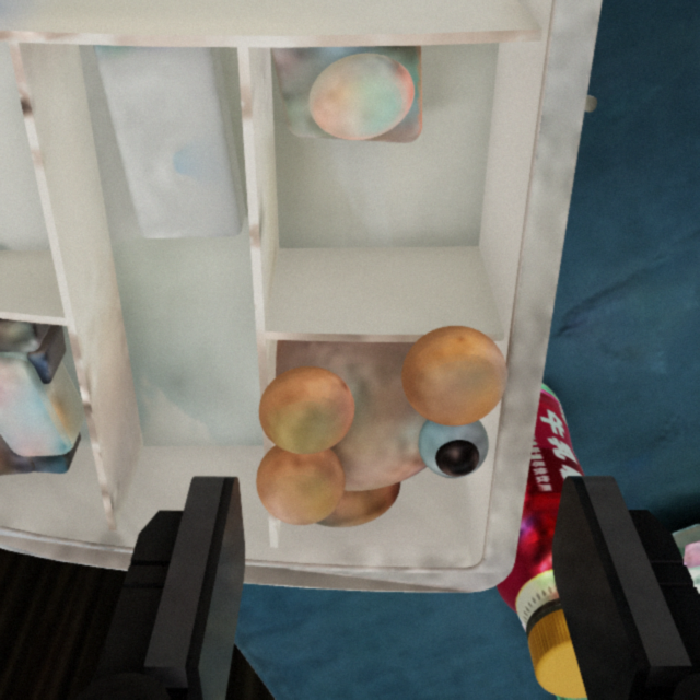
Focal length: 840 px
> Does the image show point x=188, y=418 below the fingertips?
No.
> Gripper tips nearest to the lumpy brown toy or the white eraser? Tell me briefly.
closer: the lumpy brown toy
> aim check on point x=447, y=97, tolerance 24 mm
no
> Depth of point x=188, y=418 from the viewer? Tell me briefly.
Looks like 221 mm.
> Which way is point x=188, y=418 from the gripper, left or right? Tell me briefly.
From what I can see, left.
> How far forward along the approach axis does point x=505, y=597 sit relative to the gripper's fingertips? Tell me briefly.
Close to 152 mm.
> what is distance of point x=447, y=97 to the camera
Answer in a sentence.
Its depth is about 177 mm.
